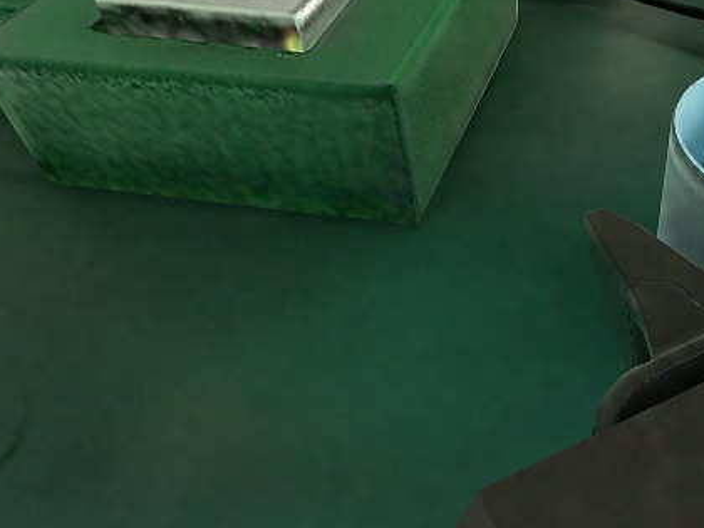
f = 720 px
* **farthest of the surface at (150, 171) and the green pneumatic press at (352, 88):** The surface at (150, 171).
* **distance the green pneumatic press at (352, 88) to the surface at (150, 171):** 78 mm.
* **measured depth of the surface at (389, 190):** 194 mm.
